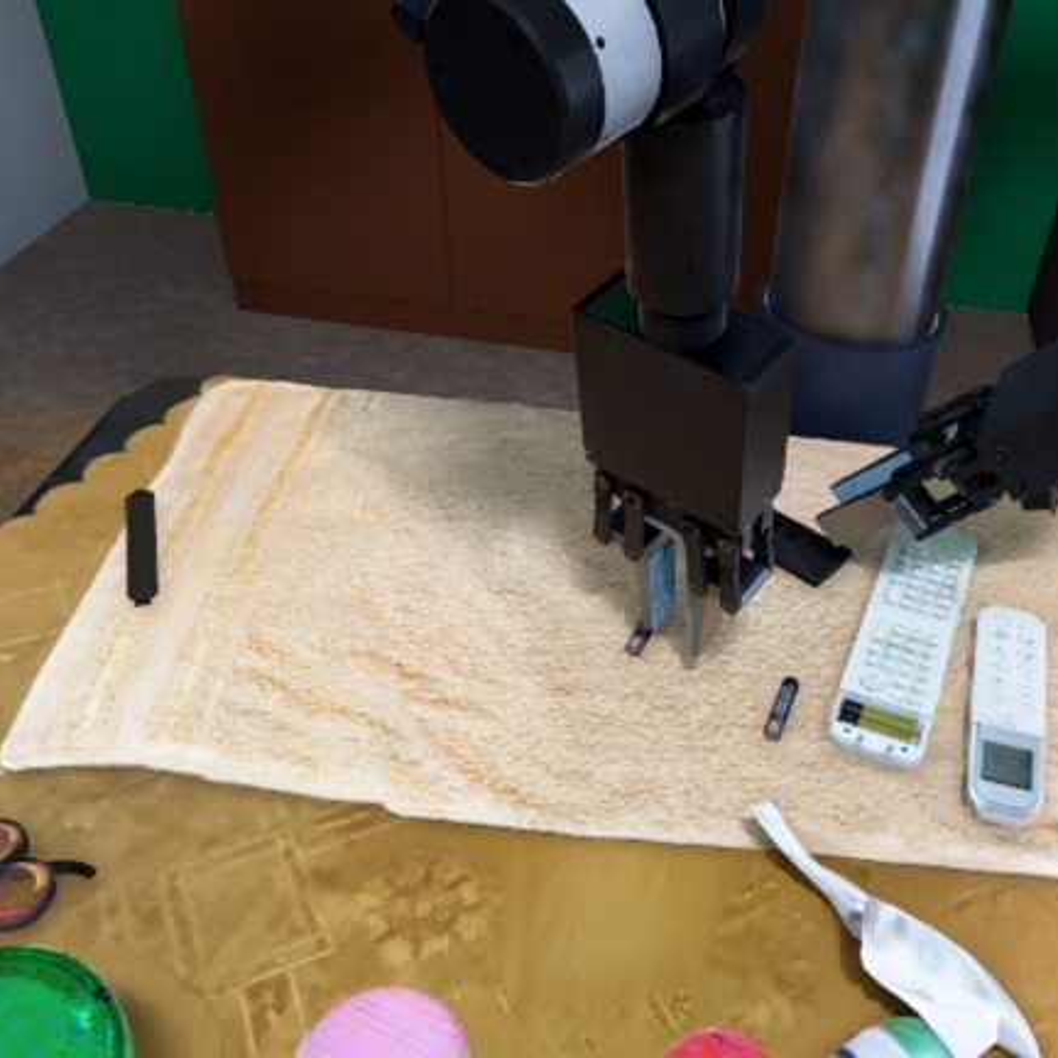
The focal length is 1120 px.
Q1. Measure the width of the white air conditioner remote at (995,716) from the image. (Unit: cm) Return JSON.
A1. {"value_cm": 4.3}

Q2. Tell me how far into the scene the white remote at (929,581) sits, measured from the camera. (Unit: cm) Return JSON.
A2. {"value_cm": 71.8}

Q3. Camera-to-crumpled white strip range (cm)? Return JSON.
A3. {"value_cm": 49.4}

